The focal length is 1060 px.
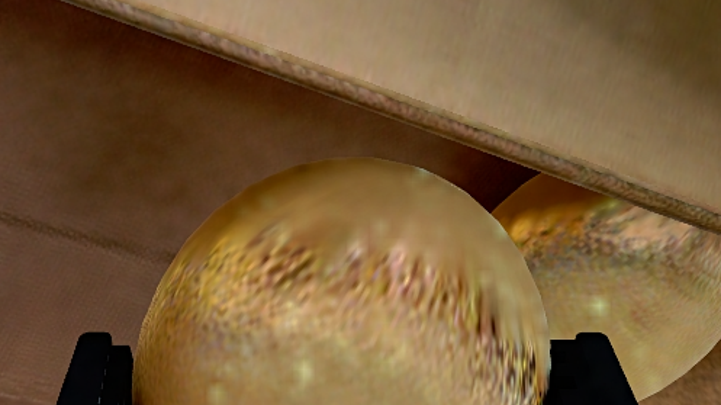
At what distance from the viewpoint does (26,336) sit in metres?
0.18

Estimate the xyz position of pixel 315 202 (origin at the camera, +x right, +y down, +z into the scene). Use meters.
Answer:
(-0.005, 0.000, 0.107)

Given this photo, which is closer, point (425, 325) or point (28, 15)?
point (425, 325)

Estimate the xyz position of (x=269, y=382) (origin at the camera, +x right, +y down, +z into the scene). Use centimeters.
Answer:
(-0.9, 1.7, 10.2)

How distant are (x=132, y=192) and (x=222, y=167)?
0.62 inches

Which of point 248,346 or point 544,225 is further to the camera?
point 544,225

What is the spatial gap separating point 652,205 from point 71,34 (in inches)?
3.48

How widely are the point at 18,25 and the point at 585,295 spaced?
0.10 meters

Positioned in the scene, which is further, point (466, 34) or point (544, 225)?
point (544, 225)

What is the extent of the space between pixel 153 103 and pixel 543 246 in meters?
0.07

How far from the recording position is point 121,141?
0.560ft

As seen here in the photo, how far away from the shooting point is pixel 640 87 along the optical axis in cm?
12.0

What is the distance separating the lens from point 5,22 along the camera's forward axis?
15.5 centimetres

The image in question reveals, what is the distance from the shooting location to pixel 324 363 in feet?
0.33

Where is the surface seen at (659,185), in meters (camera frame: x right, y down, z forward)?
(0.034, -0.002, 0.123)

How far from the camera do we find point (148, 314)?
0.376 feet

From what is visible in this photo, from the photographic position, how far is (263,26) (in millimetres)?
98

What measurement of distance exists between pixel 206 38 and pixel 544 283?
0.307 ft

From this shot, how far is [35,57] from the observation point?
159 millimetres

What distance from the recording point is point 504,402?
0.11 metres
